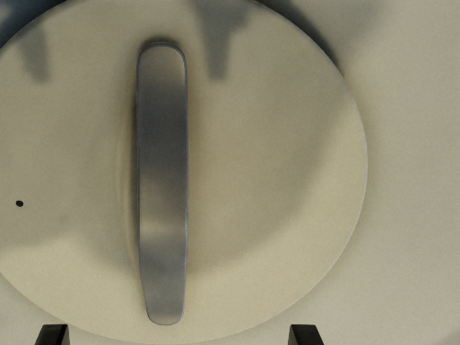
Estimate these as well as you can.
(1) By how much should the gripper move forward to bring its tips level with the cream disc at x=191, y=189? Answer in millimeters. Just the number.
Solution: 101
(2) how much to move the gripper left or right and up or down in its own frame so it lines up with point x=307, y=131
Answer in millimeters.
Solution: 60 right and 37 up
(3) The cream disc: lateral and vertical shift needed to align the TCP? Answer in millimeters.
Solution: 7 right and 7 up
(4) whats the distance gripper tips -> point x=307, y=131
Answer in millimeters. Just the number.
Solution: 121
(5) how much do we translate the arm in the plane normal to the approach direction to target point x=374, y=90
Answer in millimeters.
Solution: 94 right and 52 up
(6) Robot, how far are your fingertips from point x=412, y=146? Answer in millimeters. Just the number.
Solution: 171
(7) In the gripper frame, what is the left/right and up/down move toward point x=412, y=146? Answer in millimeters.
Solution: 120 right and 23 up
